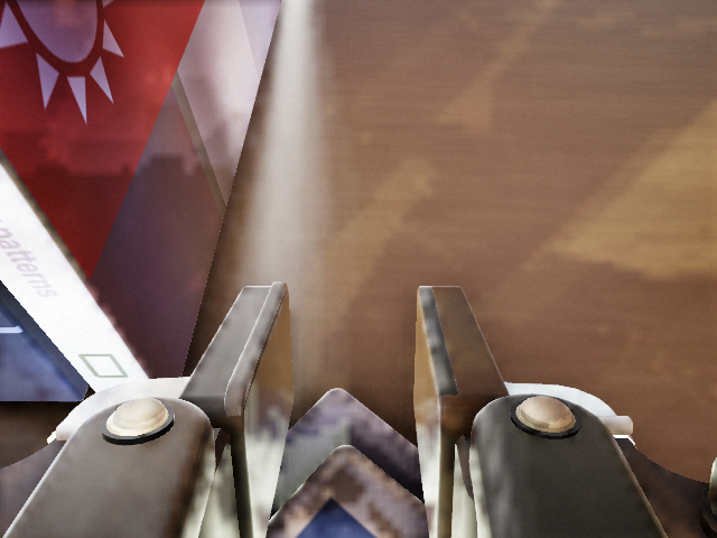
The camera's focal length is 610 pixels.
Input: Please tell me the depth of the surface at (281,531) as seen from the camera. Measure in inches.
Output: 3.0
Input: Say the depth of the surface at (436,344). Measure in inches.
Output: 2.8
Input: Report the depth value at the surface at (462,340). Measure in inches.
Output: 2.9
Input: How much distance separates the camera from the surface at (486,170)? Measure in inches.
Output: 5.9
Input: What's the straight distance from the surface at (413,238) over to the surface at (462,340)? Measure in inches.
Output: 2.5
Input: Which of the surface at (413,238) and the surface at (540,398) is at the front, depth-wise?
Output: surface at (540,398)
